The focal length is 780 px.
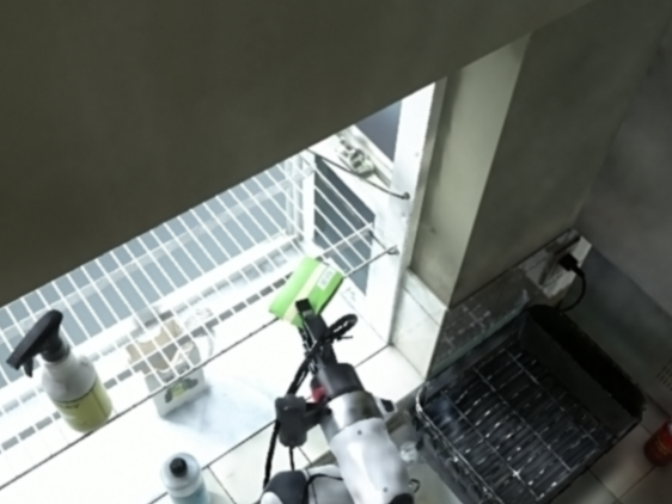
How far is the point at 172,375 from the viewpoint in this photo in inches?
54.40

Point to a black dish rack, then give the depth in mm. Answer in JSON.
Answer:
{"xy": [495, 337], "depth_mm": 1588}

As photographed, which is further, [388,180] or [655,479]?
[655,479]

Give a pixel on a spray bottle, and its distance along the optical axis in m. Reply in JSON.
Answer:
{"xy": [73, 378], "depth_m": 1.004}

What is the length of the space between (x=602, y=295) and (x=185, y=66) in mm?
1232

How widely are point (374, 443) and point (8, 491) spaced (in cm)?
72.9

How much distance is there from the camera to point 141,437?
1448mm

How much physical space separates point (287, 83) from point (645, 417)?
50.20 inches

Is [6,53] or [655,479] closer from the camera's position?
[6,53]

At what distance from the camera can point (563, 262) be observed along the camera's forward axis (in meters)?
1.49

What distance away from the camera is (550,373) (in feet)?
5.23

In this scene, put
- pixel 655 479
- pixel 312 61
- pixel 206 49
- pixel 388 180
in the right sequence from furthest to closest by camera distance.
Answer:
1. pixel 655 479
2. pixel 388 180
3. pixel 312 61
4. pixel 206 49

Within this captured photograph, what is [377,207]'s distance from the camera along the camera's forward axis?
133.2 centimetres

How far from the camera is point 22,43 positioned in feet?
1.56

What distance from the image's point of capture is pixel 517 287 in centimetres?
146.9

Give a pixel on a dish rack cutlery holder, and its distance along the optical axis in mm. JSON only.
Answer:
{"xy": [598, 387], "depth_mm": 1478}

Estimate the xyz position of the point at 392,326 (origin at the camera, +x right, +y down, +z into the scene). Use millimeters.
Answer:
(112, 148, 1527)

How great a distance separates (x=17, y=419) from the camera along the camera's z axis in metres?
1.46

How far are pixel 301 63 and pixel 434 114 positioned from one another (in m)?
0.44

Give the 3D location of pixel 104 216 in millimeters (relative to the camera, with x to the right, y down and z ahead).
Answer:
(-182, -27, 623)
